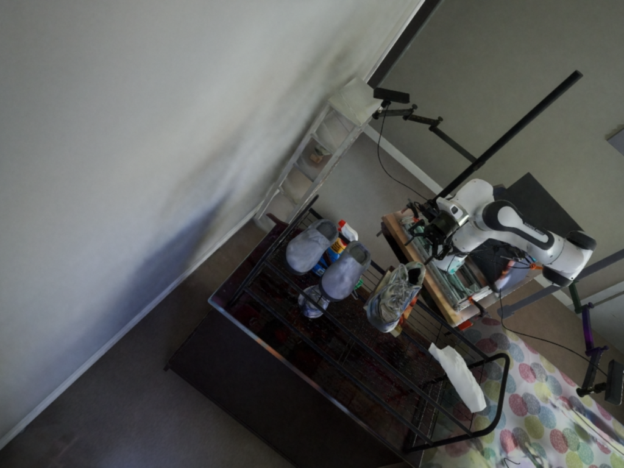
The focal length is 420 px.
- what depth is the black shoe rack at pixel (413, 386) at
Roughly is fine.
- 1.2 m, roughly.
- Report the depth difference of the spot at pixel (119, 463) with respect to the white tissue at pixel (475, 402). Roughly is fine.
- Looks like 0.4 m.
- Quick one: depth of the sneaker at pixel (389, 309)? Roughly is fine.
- 1.2 m from the camera.
